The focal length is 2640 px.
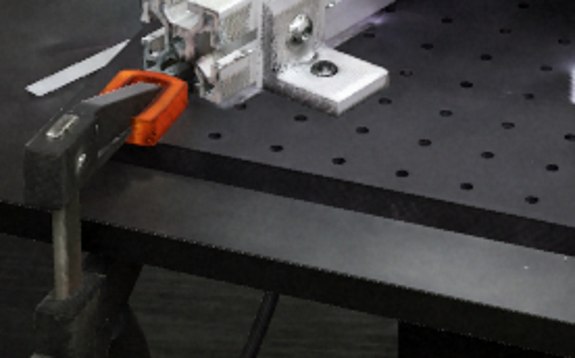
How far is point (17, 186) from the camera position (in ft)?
3.289

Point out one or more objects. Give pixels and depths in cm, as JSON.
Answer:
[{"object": "flat paper strip", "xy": [107, 55], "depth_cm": 109.0}]

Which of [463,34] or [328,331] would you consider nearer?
[463,34]

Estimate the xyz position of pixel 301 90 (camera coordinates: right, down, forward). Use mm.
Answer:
(5, -35, 1029)

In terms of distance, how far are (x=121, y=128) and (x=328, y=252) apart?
96mm

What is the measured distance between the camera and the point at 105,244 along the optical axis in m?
0.985

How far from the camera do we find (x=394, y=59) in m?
1.066

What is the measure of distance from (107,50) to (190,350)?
1170 millimetres

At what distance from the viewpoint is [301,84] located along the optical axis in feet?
3.383

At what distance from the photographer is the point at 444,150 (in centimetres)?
100.2

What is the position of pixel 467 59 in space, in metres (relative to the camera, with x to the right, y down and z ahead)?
(0.073, -0.049, 1.067)

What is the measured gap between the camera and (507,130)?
101.6cm

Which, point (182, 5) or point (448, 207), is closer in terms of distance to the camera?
point (448, 207)

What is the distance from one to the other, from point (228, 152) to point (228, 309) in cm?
130.8

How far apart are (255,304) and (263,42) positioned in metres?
1.286

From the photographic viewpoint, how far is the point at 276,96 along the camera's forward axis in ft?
3.407

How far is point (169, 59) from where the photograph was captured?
104.1 cm

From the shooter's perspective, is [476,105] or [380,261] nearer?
[380,261]
